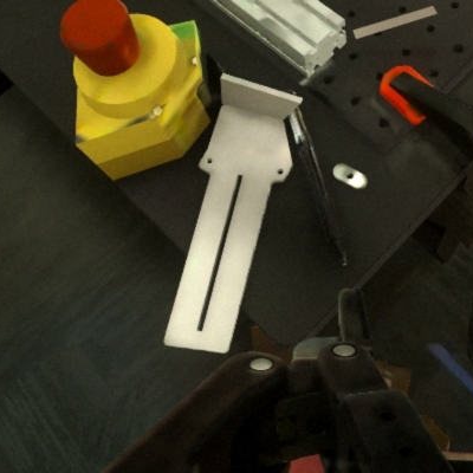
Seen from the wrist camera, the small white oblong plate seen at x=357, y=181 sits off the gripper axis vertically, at 0.4 centimetres up.
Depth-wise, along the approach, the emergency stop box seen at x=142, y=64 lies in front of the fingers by 18.1 centimetres.
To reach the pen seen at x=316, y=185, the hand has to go left.
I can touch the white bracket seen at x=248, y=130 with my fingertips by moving 7.9 centimetres left, 3.4 centimetres up and 22.3 centimetres forward.
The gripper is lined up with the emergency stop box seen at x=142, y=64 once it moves 13.7 centimetres left and 7.7 centimetres up.
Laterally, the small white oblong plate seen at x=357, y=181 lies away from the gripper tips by 0.5 centimetres left.
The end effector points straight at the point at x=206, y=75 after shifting 10.7 centimetres left and 7.1 centimetres up.
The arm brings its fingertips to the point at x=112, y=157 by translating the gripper 16.5 centimetres left, 1.9 centimetres up and 19.5 centimetres forward.
